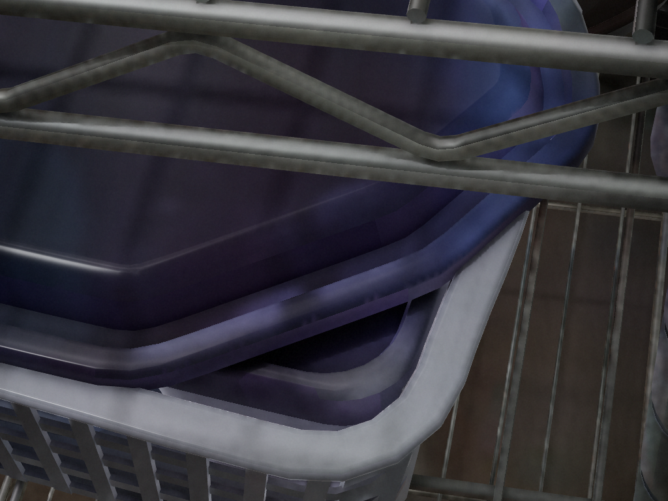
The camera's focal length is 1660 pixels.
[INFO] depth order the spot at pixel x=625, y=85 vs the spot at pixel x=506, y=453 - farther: the spot at pixel x=625, y=85
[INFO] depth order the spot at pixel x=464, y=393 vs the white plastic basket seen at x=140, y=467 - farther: the spot at pixel x=464, y=393
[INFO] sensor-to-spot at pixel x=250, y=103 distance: 18.0 inches
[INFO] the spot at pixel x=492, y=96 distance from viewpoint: 17.8 inches
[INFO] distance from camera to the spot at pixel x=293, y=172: 17.3 inches
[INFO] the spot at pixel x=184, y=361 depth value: 16.4 inches
